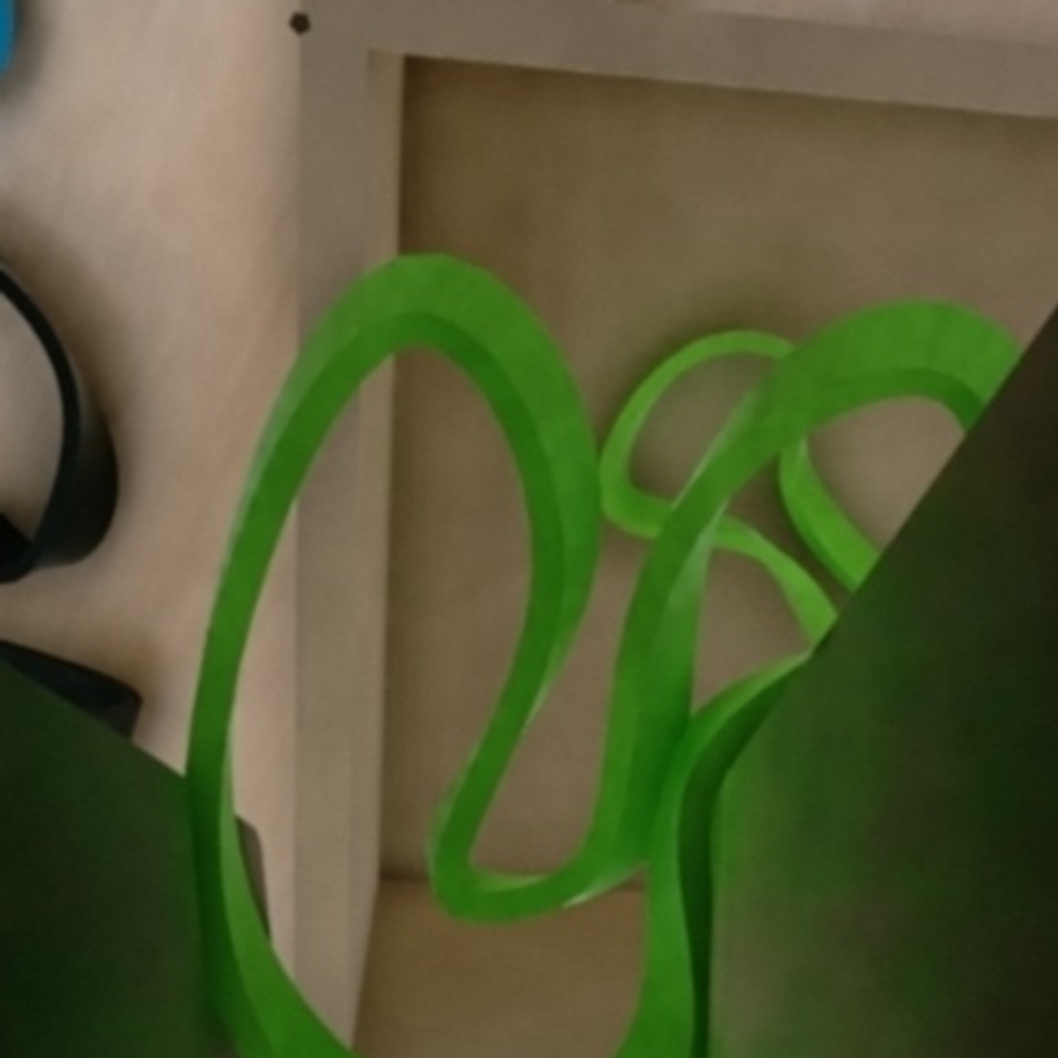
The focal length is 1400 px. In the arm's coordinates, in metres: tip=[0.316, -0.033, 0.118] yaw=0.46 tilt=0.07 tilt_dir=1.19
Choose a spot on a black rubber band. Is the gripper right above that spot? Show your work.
Black rubber band: pixel (61, 545)
Going straight down, the gripper lands at: (490, 518)
Gap right in the picture ~ -0.046 m
Gap up in the picture ~ -0.001 m
Picture right, in the arm's axes = (cos(yaw), sin(yaw)) = (cos(0.46), sin(0.46)) = (0.896, 0.444)
Picture up, in the arm's axes = (-sin(yaw), cos(yaw)) = (-0.444, 0.896)
Move = gap right * picture right + gap up * picture up = -0.046 * (0.896, 0.444) + (-0.001) * (-0.444, 0.896) = (-0.041, -0.021) m
Target = tip + move = (0.316, -0.033) + (-0.041, -0.021) = (0.275, -0.054) m
Length of the move = sqrt((-0.041)**2 + (-0.021)**2) = 0.046 m
Lined up (within 0.02 m)? 0.046 >= 0.02, so no
